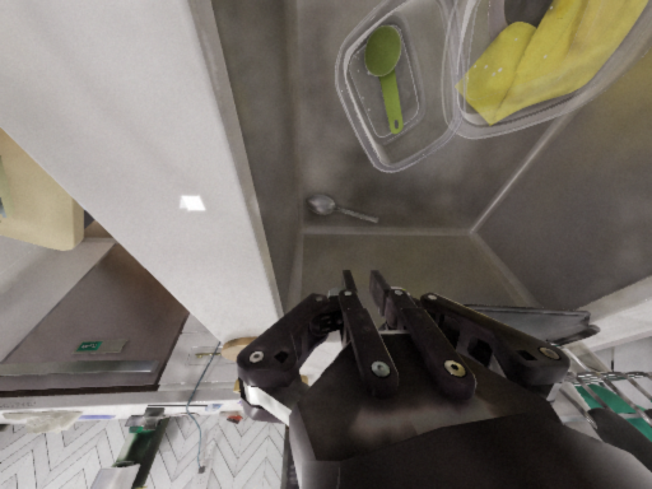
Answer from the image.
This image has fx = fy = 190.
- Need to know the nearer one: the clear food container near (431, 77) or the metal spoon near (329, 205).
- The clear food container.
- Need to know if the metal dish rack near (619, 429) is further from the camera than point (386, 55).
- Nope.
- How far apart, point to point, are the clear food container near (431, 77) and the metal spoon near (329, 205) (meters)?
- 0.22 m.
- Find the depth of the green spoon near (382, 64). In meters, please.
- 0.22 m.
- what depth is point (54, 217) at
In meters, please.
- 0.33 m.
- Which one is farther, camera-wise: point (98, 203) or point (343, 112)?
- Point (343, 112).
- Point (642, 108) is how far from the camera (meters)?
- 0.22 m.
